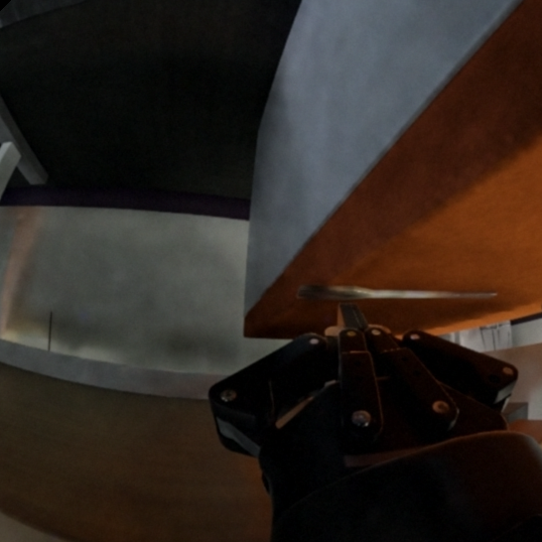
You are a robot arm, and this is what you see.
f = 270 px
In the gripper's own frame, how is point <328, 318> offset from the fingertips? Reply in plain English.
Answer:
In the gripper frame, the offset from the fingertips to point <328, 318> is 0.2 centimetres to the left, 3.8 centimetres down and 7.5 centimetres forward.
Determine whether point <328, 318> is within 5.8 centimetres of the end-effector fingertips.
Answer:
Nope
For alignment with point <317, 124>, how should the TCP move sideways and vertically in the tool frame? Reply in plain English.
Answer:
Shift 1.8 centimetres to the left and 12.9 centimetres up.
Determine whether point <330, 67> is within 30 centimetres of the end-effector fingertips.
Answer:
Yep
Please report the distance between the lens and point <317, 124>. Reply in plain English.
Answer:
About 17.9 centimetres from the camera.
